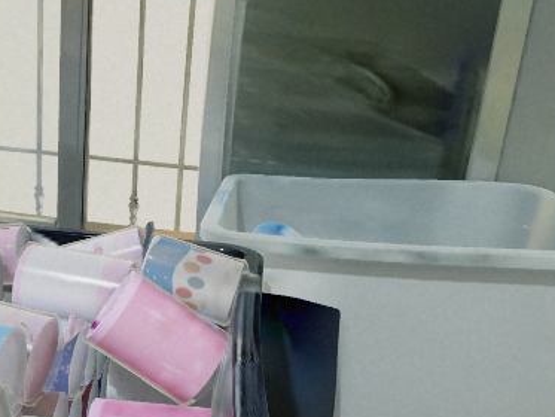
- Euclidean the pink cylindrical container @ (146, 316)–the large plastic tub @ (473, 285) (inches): 19.5
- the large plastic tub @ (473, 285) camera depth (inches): 34.2
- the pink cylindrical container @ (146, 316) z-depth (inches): 20.7
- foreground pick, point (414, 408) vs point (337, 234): point (414, 408)
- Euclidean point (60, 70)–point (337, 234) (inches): 23.4
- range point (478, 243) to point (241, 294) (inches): 27.9
